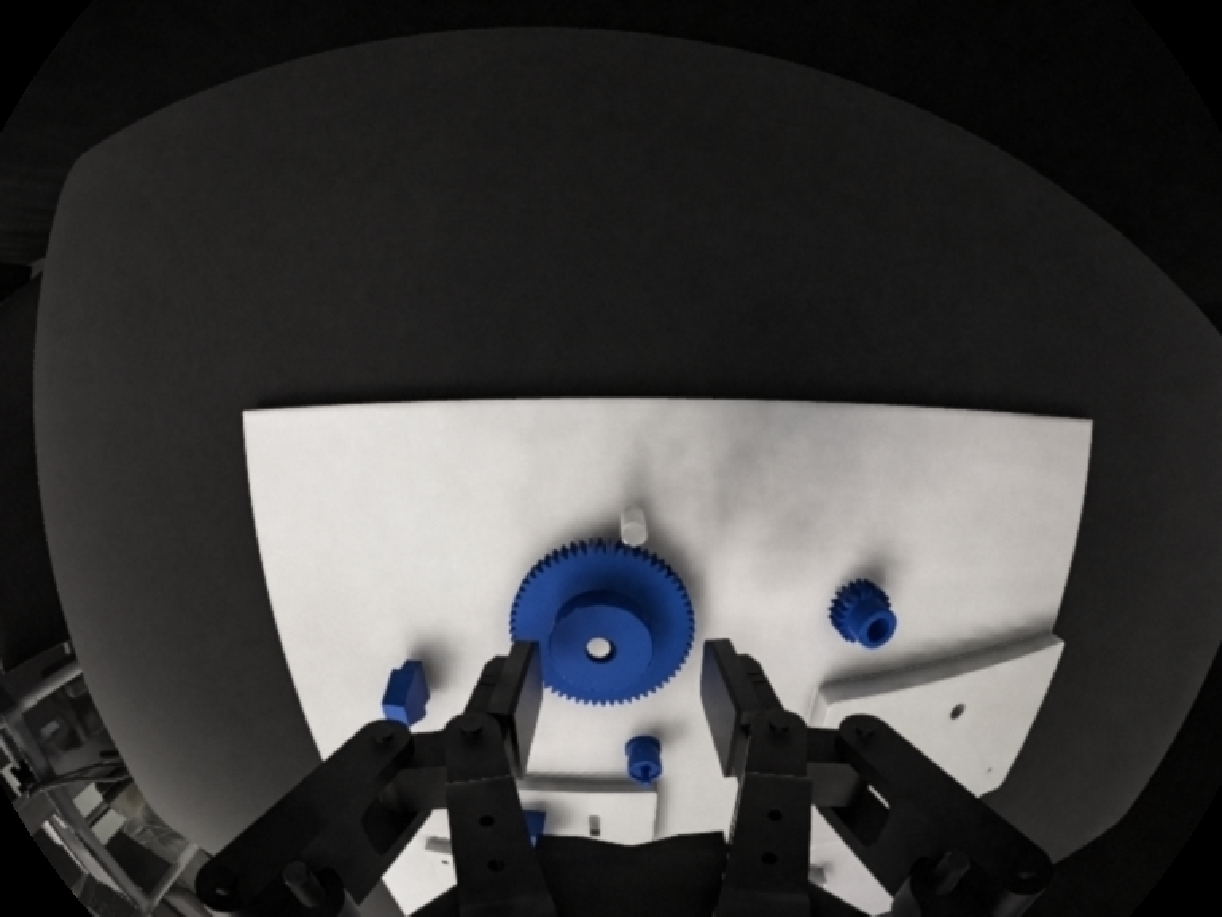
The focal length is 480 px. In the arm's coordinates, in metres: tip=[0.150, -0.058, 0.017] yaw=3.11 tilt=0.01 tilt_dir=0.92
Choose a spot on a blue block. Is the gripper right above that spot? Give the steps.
Blue block: pixel (406, 688)
Spot straight below the gripper: (621, 649)
Offset right in the image ≈ -0.077 m
Offset up in the image ≈ -0.024 m
Image right, in the arm's axes = (cos(yaw), sin(yaw)) = (cos(3.11), sin(3.11)) = (-1.000, 0.032)
Image up, in the arm's axes = (-sin(yaw), cos(yaw)) = (-0.032, -1.000)
Move = offset right * image right + offset up * image up = -0.077 * (-1.000, 0.032) + (-0.024) * (-0.032, -1.000) = (0.078, 0.022) m
New position = tip + move = (0.150, -0.058) + (0.078, 0.022) = (0.228, -0.036) m
Distance to move = sqrt(0.078^2 + 0.022^2) = 0.081 m
Lined up (within 0.02 m)? 0.081 >= 0.02, so no
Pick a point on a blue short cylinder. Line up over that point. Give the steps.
Blue short cylinder: pixel (638, 768)
Spot straight below the gripper: (621, 649)
Offset right in the image ≈ 0.007 m
Offset up in the image ≈ -0.062 m
Image right, in the arm's axes = (cos(yaw), sin(yaw)) = (cos(3.11), sin(3.11)) = (-1.000, 0.032)
Image up, in the arm's axes = (-sin(yaw), cos(yaw)) = (-0.032, -1.000)
Move = offset right * image right + offset up * image up = 0.007 * (-1.000, 0.032) + (-0.062) * (-0.032, -1.000) = (-0.005, 0.062) m
New position = tip + move = (0.150, -0.058) + (-0.005, 0.062) = (0.145, 0.004) m
Distance to move = sqrt((-0.005)^2 + 0.062^2) = 0.062 m
Lined up before the move (within 0.02 m)? 0.062 >= 0.02, so no
